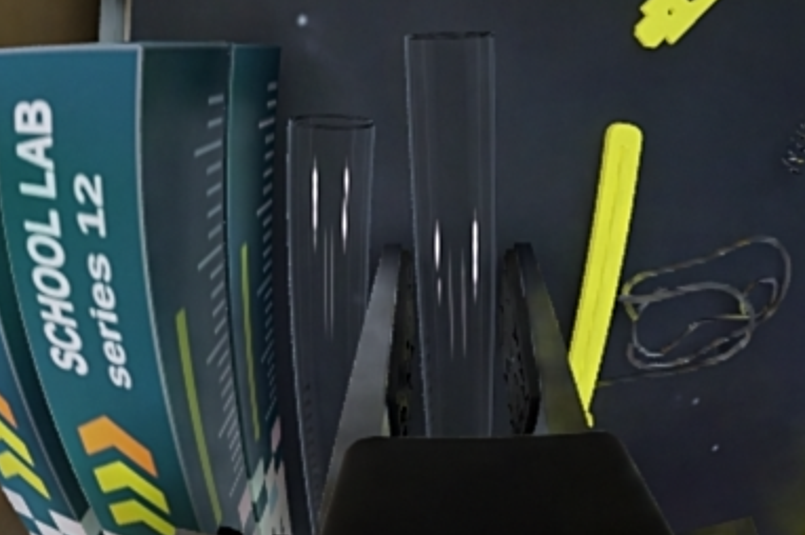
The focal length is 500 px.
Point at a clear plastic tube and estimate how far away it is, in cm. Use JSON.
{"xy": [462, 209], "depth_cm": 10.1}
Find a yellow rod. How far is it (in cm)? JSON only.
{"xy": [605, 249], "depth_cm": 11.8}
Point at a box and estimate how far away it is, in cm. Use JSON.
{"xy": [127, 199], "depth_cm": 5.9}
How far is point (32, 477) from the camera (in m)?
0.080
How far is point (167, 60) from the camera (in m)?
0.060
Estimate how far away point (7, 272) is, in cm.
6.8
